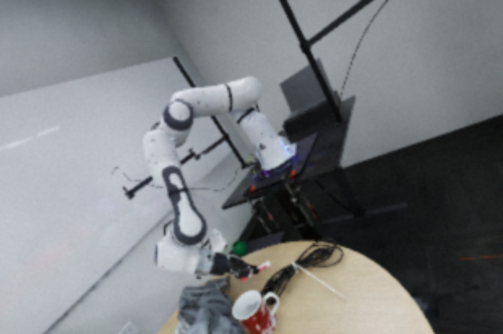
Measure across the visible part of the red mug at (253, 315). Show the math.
Actual span ≈ 12.3 cm
Endpoints: (232, 313), (275, 317)
Apparent span = sqrt((275 - 232)^2 + (317 - 313)^2) = 43 px
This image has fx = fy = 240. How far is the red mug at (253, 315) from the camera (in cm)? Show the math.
Distance from the camera = focal length * actual span / apparent span = 240 * 12.3 / 43 = 68.7 cm
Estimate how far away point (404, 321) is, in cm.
50.9
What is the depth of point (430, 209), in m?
1.676
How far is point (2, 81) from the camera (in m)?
1.512
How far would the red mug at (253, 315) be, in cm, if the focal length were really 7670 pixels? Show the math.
Distance from the camera = focal length * actual span / apparent span = 7670 * 12.3 / 43 = 2194.0 cm
